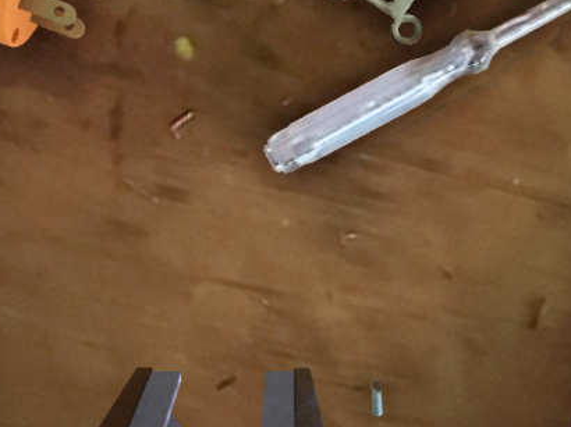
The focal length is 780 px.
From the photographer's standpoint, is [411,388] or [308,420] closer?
[308,420]

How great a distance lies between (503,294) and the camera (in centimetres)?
25.5

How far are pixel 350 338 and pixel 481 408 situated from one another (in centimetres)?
4.9

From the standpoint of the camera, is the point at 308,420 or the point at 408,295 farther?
the point at 408,295

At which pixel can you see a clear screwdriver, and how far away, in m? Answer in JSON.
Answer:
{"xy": [355, 106], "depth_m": 0.239}

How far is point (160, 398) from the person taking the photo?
7.48 inches

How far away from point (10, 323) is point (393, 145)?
0.138m

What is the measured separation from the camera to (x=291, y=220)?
254 millimetres

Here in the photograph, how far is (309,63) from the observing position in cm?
25.1

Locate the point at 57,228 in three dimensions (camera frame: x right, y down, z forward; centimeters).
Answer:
(-7.4, 0.5, 25.5)

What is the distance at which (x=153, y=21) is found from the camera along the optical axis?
0.824ft

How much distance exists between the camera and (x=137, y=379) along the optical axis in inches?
7.83

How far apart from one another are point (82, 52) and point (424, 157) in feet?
0.377

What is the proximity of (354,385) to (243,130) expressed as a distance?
3.60 inches

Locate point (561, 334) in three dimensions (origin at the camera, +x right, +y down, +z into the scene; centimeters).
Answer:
(9.0, 4.0, 25.5)

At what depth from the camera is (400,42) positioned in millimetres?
239

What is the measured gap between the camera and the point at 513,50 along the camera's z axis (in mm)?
250
